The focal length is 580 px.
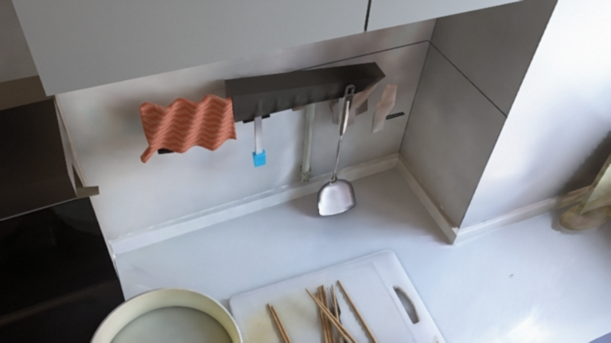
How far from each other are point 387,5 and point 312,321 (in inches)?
29.12

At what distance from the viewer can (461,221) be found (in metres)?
1.356

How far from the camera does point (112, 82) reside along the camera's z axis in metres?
0.622

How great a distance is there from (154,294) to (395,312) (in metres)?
0.510

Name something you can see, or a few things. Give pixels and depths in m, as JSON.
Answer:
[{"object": "hanging brush", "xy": [304, 175], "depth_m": 1.392}, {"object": "silver hanging spatula", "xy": [337, 191], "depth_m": 1.402}, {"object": "blue-headed utensil", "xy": [258, 160], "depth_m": 1.213}]

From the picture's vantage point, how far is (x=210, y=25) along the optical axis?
620mm

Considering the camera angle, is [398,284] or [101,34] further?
[398,284]

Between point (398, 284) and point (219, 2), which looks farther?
point (398, 284)

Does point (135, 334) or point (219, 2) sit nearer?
point (219, 2)

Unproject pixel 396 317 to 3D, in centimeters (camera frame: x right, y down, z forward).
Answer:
(19.5, 31.3, 123.6)

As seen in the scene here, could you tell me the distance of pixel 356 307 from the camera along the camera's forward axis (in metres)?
1.241

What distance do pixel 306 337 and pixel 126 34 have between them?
0.798 meters

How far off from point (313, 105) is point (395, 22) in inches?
20.53

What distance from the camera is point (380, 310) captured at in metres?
1.245

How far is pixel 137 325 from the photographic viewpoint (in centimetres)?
117.6

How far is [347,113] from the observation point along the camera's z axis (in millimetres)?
1204

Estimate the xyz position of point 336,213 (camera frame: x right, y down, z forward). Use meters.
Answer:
(0.076, 0.105, 1.421)

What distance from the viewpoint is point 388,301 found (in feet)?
4.136
